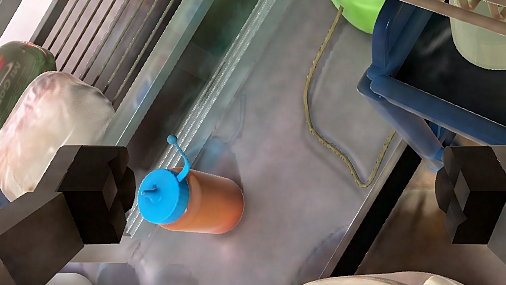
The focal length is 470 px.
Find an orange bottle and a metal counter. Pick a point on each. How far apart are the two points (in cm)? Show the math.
Orange bottle: at (211, 196), depth: about 53.2 cm
Metal counter: at (278, 8), depth: about 62.8 cm
Difference in the image plane: about 24.9 cm
Depth difference = 62.8 - 53.2 = 9.6 cm
Straight-line distance = sqrt(difference in the image plane^2 + depth difference^2) = sqrt(24.9^2 + 9.6^2) = 26.7 cm
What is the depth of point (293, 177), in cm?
57.3
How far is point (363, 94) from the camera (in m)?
0.338
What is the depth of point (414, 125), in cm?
39.8
